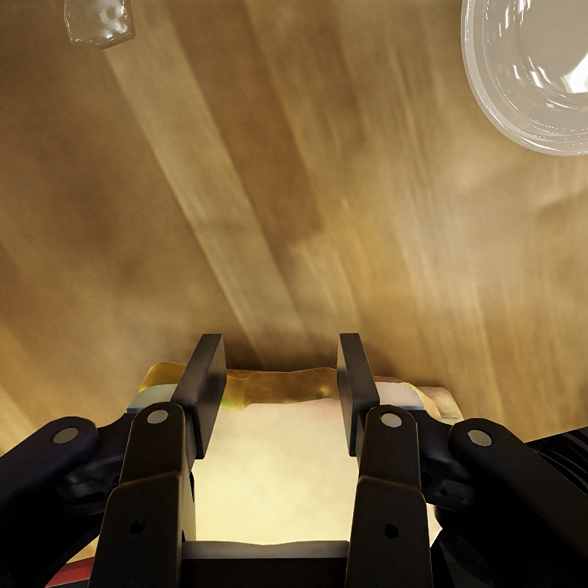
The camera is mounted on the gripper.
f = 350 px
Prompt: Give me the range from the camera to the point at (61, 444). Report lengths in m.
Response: about 0.07 m

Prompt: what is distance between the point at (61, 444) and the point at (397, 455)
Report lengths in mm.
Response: about 72 mm

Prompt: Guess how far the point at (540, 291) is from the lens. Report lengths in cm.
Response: about 16 cm

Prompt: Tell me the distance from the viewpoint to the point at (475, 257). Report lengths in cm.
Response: about 15 cm

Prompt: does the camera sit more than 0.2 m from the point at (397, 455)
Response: no

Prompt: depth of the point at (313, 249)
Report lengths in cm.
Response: about 15 cm

